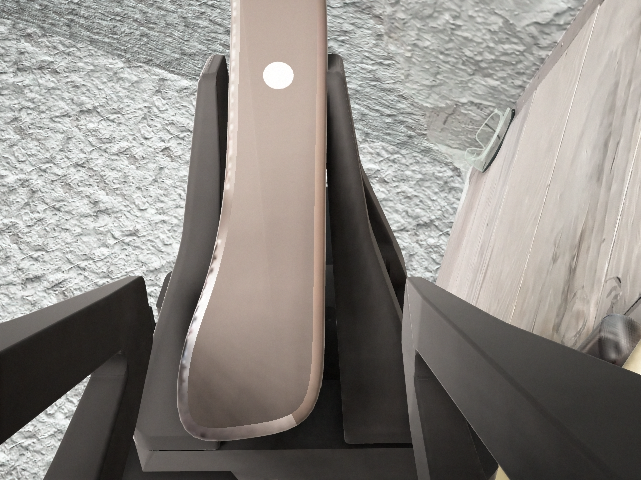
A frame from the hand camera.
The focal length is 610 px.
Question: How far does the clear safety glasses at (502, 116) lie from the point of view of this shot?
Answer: 1008 millimetres

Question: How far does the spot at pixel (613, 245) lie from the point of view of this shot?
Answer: 409 millimetres

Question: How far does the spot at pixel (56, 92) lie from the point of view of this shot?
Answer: 1405 millimetres

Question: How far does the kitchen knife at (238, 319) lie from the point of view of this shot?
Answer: 100 millimetres

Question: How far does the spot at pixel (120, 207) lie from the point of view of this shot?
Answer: 1322 millimetres

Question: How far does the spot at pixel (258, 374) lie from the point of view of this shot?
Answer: 98 millimetres

